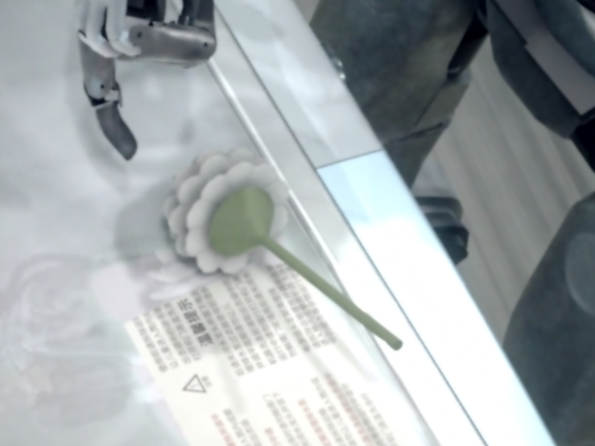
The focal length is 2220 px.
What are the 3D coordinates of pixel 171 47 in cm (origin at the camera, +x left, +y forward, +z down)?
(4.9, 86.6, -6.8)

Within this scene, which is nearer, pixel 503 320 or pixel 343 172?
pixel 343 172

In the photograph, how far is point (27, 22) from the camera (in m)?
1.049

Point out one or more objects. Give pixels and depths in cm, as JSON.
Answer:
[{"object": "artificial flower", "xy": [233, 192], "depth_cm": 96.2}]

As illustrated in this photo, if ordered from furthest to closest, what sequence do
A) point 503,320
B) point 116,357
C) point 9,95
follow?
1. point 503,320
2. point 9,95
3. point 116,357

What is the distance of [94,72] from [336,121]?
16.3 cm

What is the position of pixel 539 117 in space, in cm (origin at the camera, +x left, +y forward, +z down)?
(-13.8, 126.2, -6.0)

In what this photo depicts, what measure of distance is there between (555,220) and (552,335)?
0.878m

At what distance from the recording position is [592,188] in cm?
216.1

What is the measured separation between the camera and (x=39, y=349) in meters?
0.945

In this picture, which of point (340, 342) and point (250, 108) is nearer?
point (340, 342)

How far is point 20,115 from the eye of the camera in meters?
1.016

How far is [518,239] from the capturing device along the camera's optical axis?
6.910 ft

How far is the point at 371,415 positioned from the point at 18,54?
0.793 feet

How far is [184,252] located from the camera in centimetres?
97.2

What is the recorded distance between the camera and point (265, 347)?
0.968 m

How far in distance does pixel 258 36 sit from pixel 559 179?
1127 millimetres

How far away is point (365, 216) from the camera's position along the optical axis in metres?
1.018
